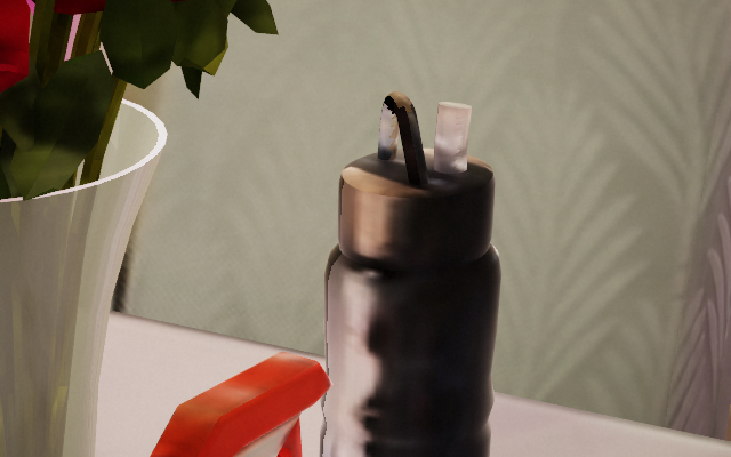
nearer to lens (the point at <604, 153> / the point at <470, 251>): point at <470, 251>
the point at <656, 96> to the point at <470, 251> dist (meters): 0.53
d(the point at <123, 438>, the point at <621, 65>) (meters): 0.41
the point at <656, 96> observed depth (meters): 1.55
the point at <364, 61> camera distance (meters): 1.63
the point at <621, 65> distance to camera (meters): 1.56
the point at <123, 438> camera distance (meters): 1.35
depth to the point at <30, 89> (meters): 0.82
